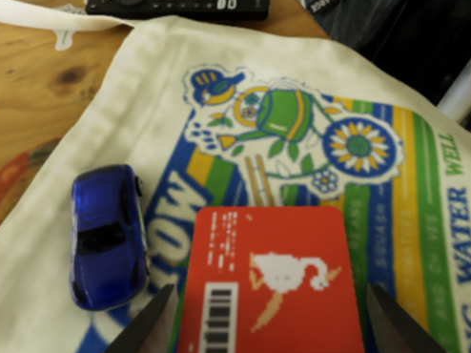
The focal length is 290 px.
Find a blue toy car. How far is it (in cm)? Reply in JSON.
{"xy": [101, 241], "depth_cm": 13.3}
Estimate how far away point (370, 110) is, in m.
0.196
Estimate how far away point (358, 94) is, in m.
0.203
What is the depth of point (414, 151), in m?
0.180
